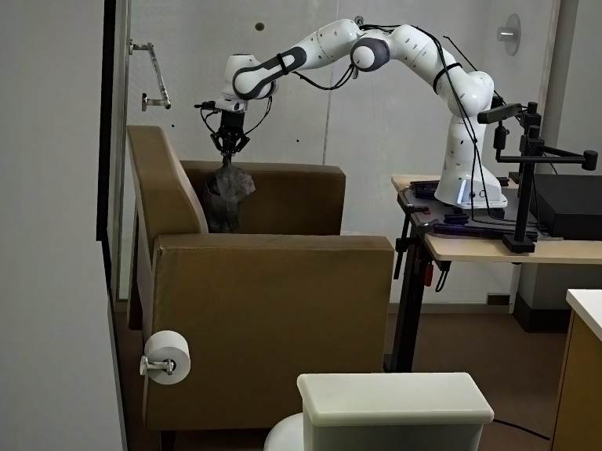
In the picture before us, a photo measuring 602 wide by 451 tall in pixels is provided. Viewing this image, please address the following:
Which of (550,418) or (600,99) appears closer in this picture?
(550,418)

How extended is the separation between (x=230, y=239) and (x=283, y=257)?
0.163m

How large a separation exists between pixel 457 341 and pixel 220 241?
1481 millimetres

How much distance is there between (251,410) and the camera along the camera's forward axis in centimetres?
421.4

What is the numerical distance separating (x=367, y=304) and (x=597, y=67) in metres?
1.454

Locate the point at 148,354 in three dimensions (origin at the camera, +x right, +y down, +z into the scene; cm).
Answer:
(-40.8, 34.5, 373.9)

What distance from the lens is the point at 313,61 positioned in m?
4.268

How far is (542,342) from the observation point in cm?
527.0

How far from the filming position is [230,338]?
4114 mm

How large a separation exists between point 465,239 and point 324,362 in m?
0.563

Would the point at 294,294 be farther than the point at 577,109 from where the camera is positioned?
No

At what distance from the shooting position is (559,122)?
5.068m

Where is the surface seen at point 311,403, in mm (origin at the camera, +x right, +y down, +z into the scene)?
(22, 372, 2912)

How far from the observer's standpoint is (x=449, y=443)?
9.715 ft

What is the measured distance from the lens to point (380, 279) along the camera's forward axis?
4.137m

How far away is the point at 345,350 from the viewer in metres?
4.201

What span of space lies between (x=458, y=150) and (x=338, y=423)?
1515 mm

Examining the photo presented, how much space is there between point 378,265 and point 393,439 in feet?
4.048

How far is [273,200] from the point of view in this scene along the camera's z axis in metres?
4.705

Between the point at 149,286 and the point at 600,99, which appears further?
the point at 600,99

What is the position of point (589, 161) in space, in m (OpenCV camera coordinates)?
(0.782, -0.173, 3.784)

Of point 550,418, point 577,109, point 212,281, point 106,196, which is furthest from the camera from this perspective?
point 106,196

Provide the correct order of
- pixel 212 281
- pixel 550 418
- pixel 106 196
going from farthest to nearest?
pixel 106 196, pixel 550 418, pixel 212 281
